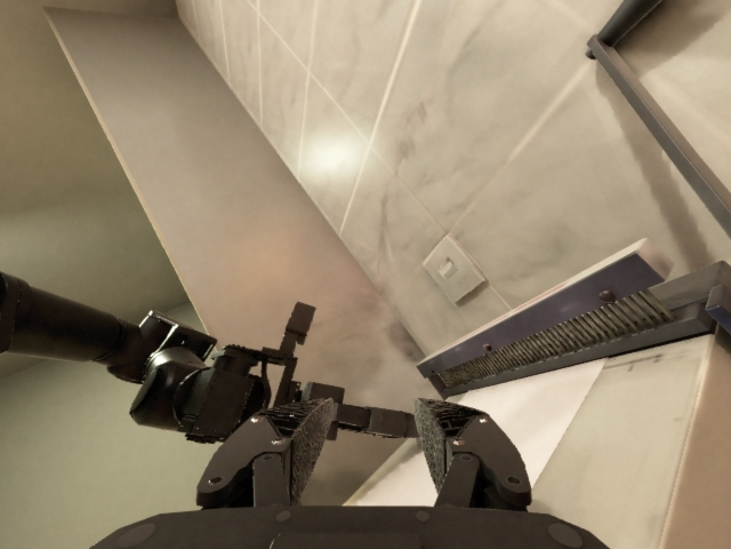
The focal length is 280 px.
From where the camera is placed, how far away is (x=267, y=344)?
699 millimetres

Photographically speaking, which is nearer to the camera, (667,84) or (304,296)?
(667,84)

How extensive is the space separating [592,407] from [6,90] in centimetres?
207.8

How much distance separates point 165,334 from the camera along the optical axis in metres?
0.542

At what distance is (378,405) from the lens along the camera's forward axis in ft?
2.278

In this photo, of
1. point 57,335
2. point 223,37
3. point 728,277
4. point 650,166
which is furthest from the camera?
point 223,37

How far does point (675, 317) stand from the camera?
7.22 inches

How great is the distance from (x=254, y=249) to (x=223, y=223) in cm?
12.3

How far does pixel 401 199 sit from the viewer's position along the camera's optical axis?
2.041 ft

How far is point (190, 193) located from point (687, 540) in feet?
3.441

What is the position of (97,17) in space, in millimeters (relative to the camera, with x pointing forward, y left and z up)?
(1144, 1032, 996)

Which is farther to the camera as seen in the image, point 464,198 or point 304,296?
point 304,296

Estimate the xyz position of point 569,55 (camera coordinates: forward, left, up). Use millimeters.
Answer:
(307, -239, 254)

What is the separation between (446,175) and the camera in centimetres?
50.4

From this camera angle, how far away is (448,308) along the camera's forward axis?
64.0 centimetres

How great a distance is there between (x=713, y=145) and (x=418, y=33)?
1.352ft

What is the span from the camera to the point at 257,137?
1.057m

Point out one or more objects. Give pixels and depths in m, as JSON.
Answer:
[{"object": "white wall switch", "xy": [468, 269], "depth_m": 0.537}]
